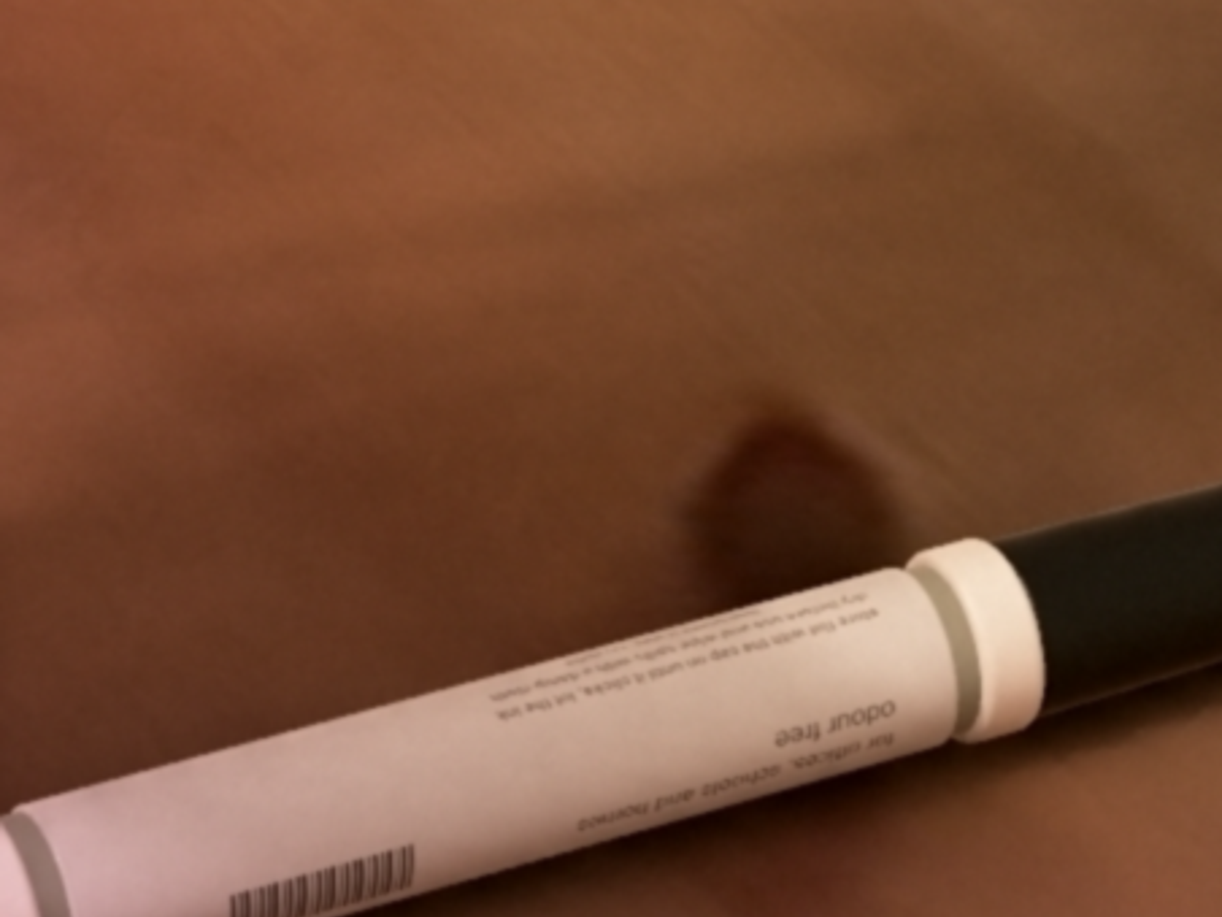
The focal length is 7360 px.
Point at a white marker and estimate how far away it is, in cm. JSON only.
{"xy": [71, 891], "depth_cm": 58.3}
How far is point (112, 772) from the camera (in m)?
0.620
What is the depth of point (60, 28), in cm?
72.3
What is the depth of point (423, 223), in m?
0.695
